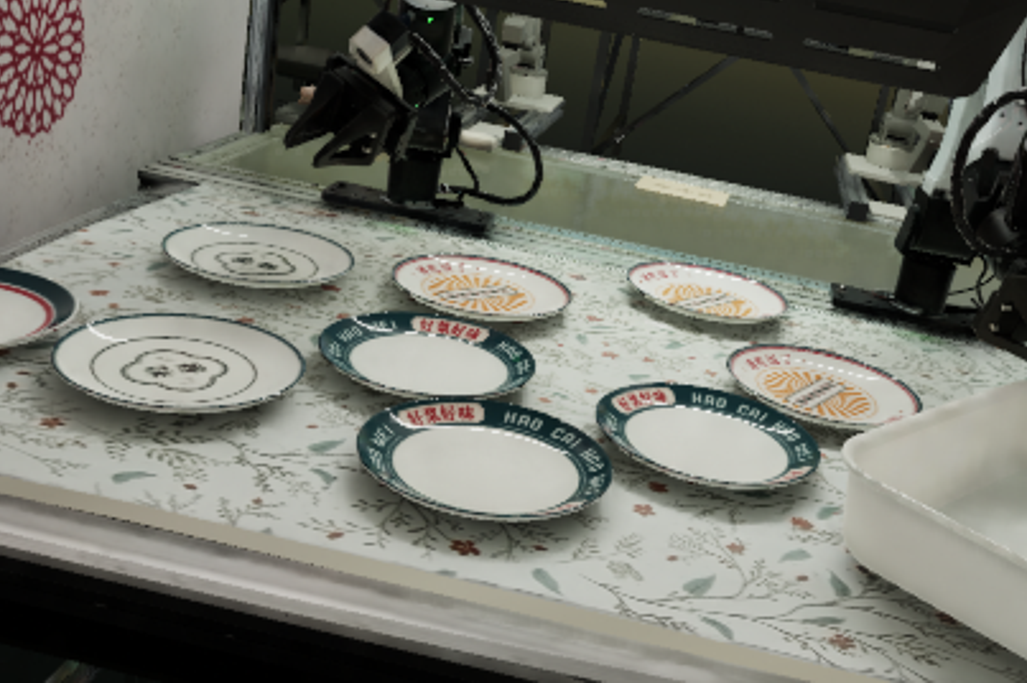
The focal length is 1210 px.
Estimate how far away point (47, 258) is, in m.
1.096
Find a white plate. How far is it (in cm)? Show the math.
Position in the image: (187, 245)
Endpoints: (161, 244), (354, 266)
Apparent span = sqrt((354 - 161)^2 + (266 - 244)^2) = 194 px
Actual span ≈ 17.9 cm
Depth = focal length * actual span / apparent span = 1210 * 17.9 / 194 = 111.6 cm
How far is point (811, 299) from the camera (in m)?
1.419
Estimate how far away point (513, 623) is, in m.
0.707
